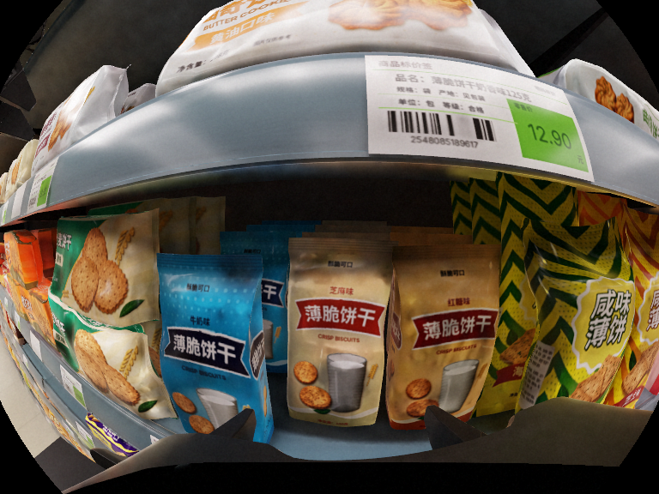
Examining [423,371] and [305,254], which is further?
[305,254]

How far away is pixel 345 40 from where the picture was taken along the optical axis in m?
0.07

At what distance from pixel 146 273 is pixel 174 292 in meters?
0.05

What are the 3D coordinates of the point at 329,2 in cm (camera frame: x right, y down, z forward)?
(0.0, -11.5, 7.8)

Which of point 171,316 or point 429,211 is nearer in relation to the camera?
point 171,316

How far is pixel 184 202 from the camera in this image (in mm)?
224

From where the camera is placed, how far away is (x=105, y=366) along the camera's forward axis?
0.488 feet

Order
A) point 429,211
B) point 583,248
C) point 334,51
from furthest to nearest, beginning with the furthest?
point 429,211 > point 583,248 > point 334,51

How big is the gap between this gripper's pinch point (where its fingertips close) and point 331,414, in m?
0.10

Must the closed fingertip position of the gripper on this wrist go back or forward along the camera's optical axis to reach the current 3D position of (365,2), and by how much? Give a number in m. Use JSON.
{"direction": "back", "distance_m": 0.027}

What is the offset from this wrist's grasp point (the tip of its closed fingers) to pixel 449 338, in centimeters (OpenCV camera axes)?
(8.3, -1.7, 6.1)

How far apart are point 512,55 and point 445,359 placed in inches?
8.15

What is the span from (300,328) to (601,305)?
0.736ft

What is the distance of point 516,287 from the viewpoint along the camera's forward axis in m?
0.16

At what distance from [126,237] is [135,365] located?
0.11 meters

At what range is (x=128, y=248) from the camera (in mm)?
164

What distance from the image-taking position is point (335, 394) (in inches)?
7.25

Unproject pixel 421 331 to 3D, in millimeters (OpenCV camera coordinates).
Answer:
(67, 62, 167)

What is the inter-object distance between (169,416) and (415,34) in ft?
1.09

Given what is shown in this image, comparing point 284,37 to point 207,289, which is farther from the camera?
point 207,289

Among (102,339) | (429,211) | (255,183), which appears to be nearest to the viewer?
(102,339)

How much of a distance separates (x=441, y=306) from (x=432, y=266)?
31mm

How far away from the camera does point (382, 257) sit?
197 millimetres

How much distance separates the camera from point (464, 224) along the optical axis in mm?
270

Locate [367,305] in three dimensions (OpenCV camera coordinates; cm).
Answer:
(2.9, 4.4, 18.4)

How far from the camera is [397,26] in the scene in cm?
7.2

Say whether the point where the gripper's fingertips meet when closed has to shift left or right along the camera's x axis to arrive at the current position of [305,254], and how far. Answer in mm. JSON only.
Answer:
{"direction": "left", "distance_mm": 25}
